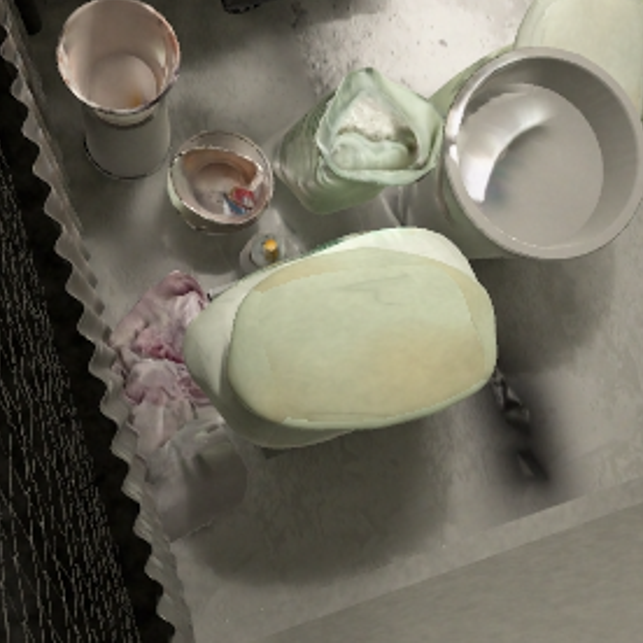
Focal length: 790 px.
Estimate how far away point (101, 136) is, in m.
2.063
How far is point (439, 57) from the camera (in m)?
2.587
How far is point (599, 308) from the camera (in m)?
2.604
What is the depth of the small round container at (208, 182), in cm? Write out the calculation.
True size ≈ 26.8 cm
Edge pixels: (175, 161), (263, 205)
Apparent size = √((263 − 175)² + (205 − 161)²) = 98 px
Depth = focal length × true size ÷ apparent size = 790 × 26.8 ÷ 98 = 216.0 cm
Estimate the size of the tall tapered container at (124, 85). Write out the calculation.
True size ≈ 27.5 cm
Edge pixels: (70, 16), (166, 95)
Apparent size = √((166 − 70)² + (95 − 16)²) = 124 px
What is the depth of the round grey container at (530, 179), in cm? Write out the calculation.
True size ≈ 54.5 cm
Edge pixels: (485, 258), (596, 65)
Apparent size = √((596 − 485)² + (258 − 65)²) = 223 px
Depth = focal length × true size ÷ apparent size = 790 × 54.5 ÷ 223 = 193.1 cm
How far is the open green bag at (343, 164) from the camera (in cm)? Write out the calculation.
True size ≈ 43.9 cm
Edge pixels: (302, 202), (419, 94)
Apparent size = √((419 − 302)² + (202 − 94)²) = 159 px
Depth = focal length × true size ÷ apparent size = 790 × 43.9 ÷ 159 = 218.1 cm
